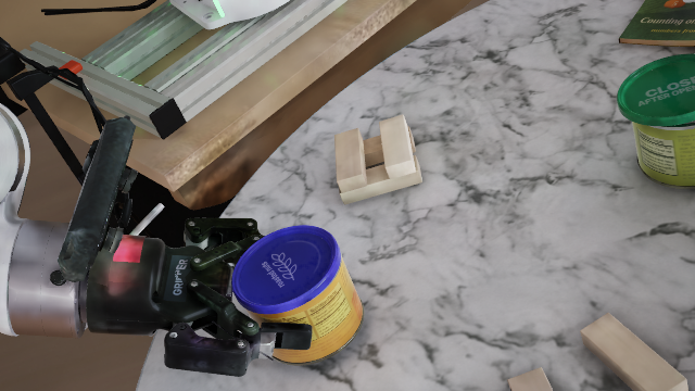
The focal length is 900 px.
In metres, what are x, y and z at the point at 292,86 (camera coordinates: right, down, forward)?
(-0.068, -0.135, 1.111)

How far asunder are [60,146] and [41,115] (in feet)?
0.172

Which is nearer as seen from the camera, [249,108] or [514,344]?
[514,344]

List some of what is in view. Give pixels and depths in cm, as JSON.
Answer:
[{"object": "container", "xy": [311, 263], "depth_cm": 67.0}, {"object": "wooden block", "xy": [629, 353], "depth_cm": 58.6}]

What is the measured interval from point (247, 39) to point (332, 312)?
1.871 feet

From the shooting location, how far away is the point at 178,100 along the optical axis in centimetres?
108.9

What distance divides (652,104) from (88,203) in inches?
16.66

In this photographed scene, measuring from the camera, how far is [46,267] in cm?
63.6

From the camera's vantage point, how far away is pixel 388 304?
0.714m

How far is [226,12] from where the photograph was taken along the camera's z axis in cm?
116.9

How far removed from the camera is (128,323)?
0.654m

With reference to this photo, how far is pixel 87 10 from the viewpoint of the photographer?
1.374m

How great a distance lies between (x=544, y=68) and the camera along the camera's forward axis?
0.890m

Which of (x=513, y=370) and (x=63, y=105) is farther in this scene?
(x=63, y=105)

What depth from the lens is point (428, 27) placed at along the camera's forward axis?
124.8 centimetres

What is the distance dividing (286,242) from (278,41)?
52.2cm

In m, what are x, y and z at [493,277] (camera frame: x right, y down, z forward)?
(0.114, 0.064, 0.699)

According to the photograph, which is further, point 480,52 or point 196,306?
point 480,52
